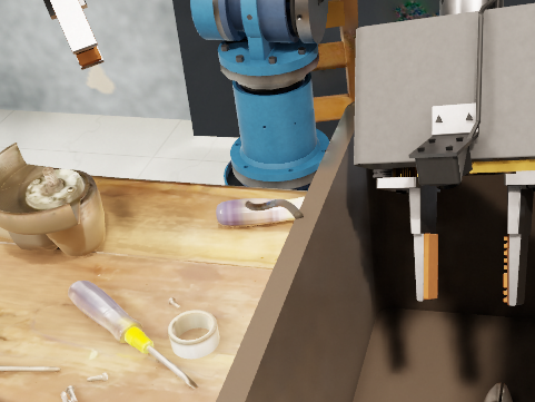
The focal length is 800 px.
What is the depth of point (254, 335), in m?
0.388
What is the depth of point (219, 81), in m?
2.329
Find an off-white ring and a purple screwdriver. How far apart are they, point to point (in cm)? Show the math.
Off-white ring: at (178, 329), depth ≈ 66.0 cm
Purple screwdriver: at (86, 292), depth ≈ 68.5 cm
Offset across the image ≈ 8.9 cm
Depth offset = 68.5 − 66.0 = 2.5 cm
Distance = √(offset across the image² + depth offset²) = √(8.9² + 2.5²) = 9.2 cm
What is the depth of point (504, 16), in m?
0.434
